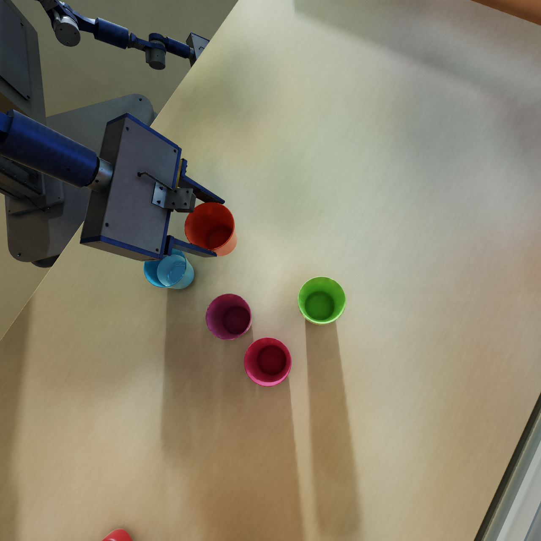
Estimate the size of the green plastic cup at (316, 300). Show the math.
Actual size ≈ 7.8 cm
Edges: (297, 300), (346, 300)
Size in the image = 346 − 297 = 49 px
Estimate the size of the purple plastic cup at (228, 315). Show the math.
Actual size ≈ 7.7 cm
Edges: (228, 293), (228, 339)
Size in the image = 339 − 293 = 46 px
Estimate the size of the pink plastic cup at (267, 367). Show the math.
Actual size ≈ 7.7 cm
Edges: (267, 337), (267, 386)
Size in the image = 386 − 337 = 49 px
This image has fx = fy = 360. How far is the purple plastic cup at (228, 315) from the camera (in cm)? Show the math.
Depth = focal length × actual size / size in the image = 360 × 7.7 / 46 = 60.3 cm
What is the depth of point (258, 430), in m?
0.635
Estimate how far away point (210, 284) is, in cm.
69.9
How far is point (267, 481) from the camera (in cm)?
61.6
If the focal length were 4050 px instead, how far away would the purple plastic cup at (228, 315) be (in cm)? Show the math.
Depth = focal length × actual size / size in the image = 4050 × 7.7 / 46 = 677.9 cm
